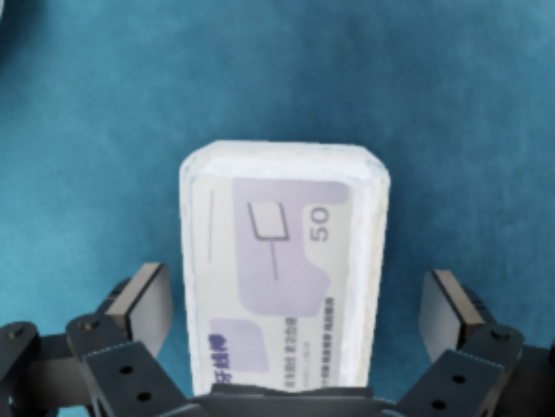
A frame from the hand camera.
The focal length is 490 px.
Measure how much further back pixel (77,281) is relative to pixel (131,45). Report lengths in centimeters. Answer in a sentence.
Relative to pixel (131,45), pixel (77,281) is further back by 2.7cm.
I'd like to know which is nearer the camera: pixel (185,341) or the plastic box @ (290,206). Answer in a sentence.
Out of pixel (185,341) and the plastic box @ (290,206), closest to the camera is the plastic box @ (290,206).
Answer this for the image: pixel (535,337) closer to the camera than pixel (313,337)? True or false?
False.
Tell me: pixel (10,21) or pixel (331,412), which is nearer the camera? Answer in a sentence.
Measured from the camera, the closer of pixel (10,21) and pixel (331,412) is pixel (331,412).
